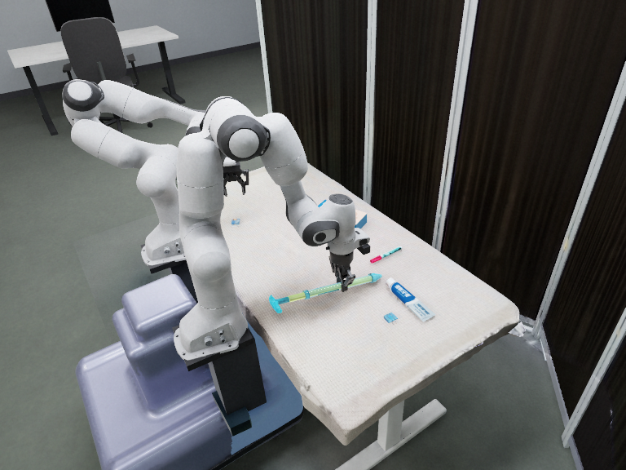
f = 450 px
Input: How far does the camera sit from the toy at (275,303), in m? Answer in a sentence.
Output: The z-distance from the camera to the toy at (275,303) is 1.37 m.
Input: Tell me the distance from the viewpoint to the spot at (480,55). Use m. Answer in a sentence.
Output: From where the picture was taken, the spot at (480,55) is about 1.74 m away.
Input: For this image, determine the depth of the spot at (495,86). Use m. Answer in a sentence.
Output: Along the camera's viewing axis, the spot at (495,86) is 1.76 m out.
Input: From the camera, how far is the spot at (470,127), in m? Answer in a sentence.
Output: The spot at (470,127) sits 1.91 m from the camera.
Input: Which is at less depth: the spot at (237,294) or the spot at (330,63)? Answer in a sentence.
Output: Checking the spot at (237,294) against the spot at (330,63), the one with less depth is the spot at (237,294).
